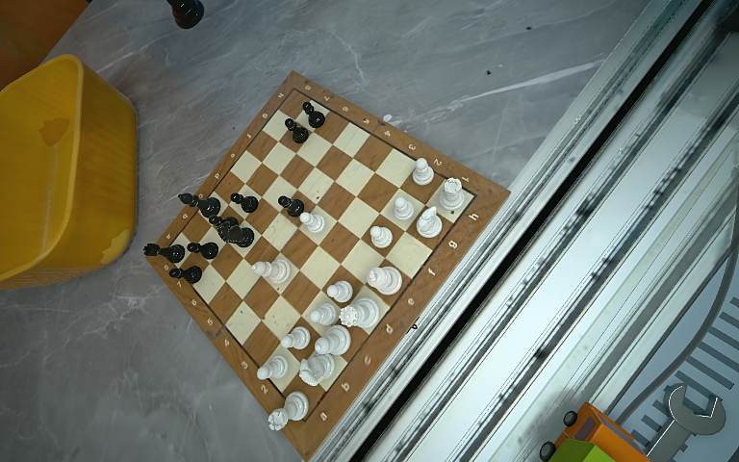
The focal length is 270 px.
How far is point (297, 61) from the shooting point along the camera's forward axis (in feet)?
0.97

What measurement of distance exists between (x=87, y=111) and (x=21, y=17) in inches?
13.75

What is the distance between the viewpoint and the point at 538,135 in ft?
0.70

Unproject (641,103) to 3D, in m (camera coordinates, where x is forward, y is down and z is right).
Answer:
(0.203, -0.095, 0.203)

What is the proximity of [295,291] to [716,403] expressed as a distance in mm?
264

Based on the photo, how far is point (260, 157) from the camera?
0.859ft

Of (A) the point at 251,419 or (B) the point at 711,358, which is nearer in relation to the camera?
(B) the point at 711,358

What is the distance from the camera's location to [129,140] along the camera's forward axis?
0.32 meters

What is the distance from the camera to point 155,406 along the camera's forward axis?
246 mm

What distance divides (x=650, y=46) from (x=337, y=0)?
0.30m

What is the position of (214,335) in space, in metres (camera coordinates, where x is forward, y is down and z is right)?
(0.231, 0.089, -0.132)

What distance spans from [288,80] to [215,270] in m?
0.20

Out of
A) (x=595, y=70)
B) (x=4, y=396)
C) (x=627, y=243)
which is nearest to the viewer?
(x=627, y=243)

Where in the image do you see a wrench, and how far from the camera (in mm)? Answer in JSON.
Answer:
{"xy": [665, 438], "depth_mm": 152}

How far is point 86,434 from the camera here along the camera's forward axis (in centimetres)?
25.8

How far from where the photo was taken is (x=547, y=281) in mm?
192

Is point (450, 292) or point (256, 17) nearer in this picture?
point (450, 292)

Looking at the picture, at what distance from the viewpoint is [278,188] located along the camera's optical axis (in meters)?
0.25
